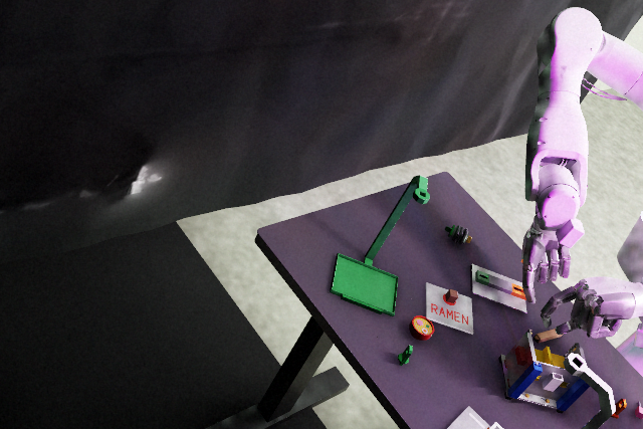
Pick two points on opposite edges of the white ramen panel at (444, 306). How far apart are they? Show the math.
True size ≈ 10.1 cm
Edges: (426, 300), (471, 316)
Size in the image = √((471 - 426)² + (316 - 300)²) = 48 px
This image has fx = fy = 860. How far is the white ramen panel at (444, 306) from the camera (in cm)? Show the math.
Depth = focal length · true size / size in the image = 860 · 10.1 / 48 = 181.0 cm
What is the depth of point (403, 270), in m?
1.756
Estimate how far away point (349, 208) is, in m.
1.828
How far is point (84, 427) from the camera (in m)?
2.064
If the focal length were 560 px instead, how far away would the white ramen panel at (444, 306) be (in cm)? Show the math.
Depth = focal length · true size / size in the image = 560 · 10.1 / 48 = 117.8 cm
